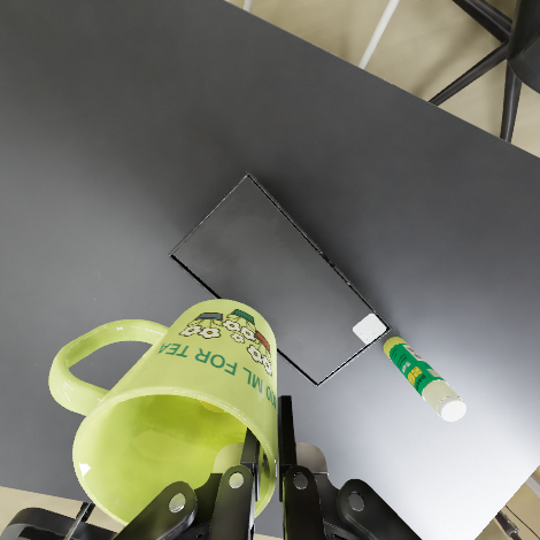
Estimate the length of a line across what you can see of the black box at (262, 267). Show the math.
True size ≈ 19.2 cm
Endpoints: (209, 214), (351, 357)
Size in the image = √((351 − 209)² + (357 − 214)²) = 202 px
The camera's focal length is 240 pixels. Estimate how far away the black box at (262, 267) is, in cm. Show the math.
Depth = focal length × true size ÷ size in the image = 240 × 19.2 ÷ 202 = 22.8 cm
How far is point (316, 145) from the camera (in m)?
0.26
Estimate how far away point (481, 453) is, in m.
0.40
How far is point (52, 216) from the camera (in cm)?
26.7
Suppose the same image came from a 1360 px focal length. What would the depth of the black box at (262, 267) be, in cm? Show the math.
Depth = focal length × true size ÷ size in the image = 1360 × 19.2 ÷ 202 = 129.3 cm
